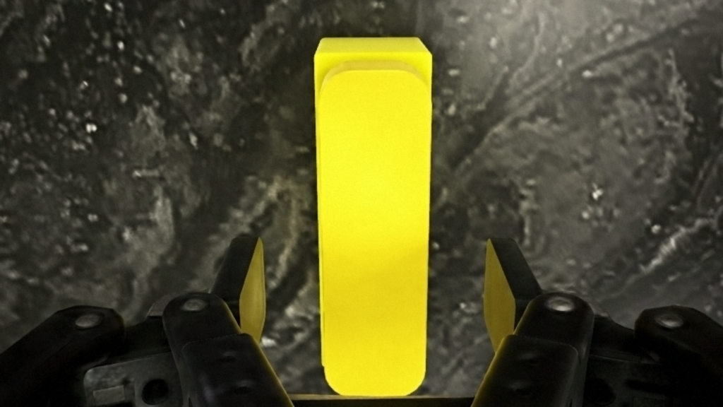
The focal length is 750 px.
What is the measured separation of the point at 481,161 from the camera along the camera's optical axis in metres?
0.249

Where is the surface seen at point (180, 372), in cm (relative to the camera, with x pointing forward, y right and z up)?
(12.2, -2.9, -2.7)

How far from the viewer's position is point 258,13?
0.233 meters

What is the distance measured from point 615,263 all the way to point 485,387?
170 mm

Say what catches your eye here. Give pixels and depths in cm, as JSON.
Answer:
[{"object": "yellow block", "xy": [382, 273], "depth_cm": 19.9}]

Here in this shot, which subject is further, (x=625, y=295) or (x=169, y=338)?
(x=625, y=295)

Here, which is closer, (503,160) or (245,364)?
(245,364)

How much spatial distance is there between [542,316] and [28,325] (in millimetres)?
200

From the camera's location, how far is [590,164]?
0.250 m

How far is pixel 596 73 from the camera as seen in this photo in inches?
9.46

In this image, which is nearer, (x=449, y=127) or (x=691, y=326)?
(x=691, y=326)

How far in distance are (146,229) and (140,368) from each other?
127 millimetres

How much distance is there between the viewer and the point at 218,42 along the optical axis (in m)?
0.236

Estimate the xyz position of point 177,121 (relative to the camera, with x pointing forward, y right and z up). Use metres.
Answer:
(0.244, -0.060, 0.026)

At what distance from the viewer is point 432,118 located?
0.244 m

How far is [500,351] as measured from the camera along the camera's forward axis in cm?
11.6

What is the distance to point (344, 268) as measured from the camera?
0.198 m

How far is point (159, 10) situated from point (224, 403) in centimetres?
16.3
